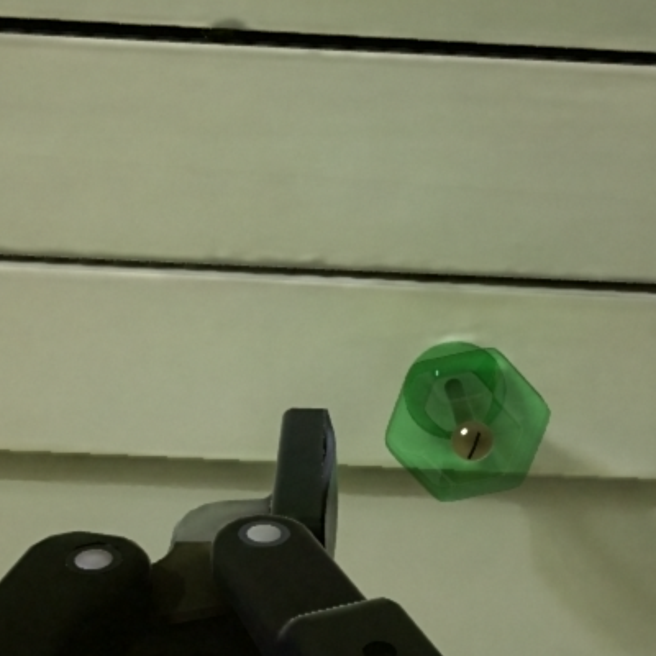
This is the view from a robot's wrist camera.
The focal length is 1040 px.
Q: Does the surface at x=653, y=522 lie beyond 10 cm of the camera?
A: yep
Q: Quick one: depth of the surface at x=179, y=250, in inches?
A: roughly 8.5 in
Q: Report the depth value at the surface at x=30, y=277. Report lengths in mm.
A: roughly 216 mm
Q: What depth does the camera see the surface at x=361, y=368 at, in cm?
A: roughly 22.3 cm
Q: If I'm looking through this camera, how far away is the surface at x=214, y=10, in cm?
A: roughly 20.1 cm
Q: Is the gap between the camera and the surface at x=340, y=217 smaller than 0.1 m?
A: nope
